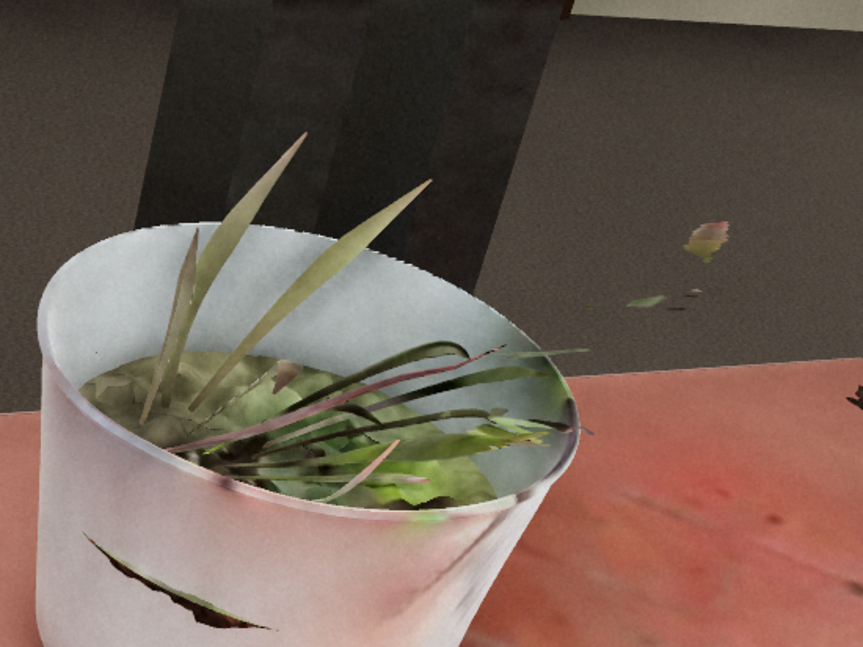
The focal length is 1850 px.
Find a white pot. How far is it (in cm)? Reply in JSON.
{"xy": [201, 289], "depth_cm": 42.1}
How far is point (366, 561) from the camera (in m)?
0.359
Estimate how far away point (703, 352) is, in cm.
227.8
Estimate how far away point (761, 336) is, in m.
2.357
